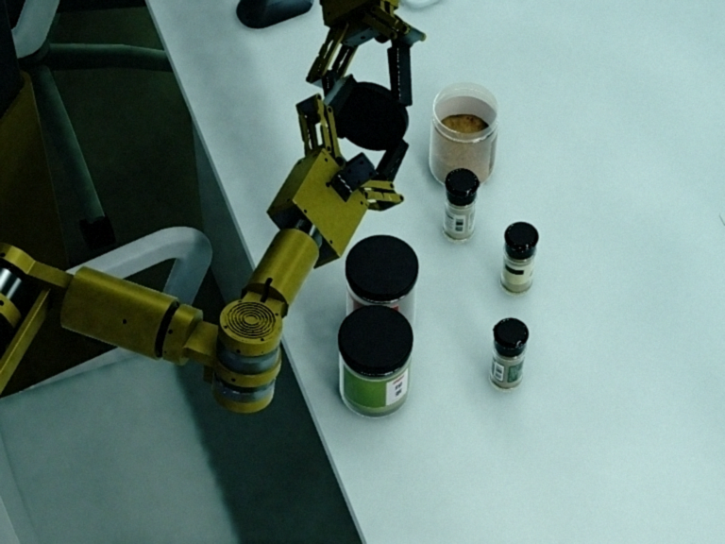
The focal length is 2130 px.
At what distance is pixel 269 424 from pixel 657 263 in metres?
0.555

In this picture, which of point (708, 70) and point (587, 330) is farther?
point (708, 70)

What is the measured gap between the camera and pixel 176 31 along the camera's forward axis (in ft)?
9.218

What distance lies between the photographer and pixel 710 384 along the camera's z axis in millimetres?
2521

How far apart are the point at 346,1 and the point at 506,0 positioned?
497 millimetres

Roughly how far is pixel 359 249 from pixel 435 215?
0.202 m

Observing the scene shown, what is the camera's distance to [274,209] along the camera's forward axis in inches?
86.26

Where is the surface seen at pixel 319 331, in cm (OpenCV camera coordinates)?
(-5.2, 7.2, 255.9)

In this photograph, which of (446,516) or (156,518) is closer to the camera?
(446,516)

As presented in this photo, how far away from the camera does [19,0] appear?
3.095 m

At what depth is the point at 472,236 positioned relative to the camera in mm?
2635

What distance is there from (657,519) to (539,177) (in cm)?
49.2

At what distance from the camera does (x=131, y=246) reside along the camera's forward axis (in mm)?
2723

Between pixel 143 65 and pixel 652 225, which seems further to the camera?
pixel 143 65

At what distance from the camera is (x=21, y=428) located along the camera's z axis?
2780 millimetres

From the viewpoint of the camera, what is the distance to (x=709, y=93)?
9.043ft

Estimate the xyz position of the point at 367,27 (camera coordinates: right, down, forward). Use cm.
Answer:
(0.6, -27.2, 237.4)
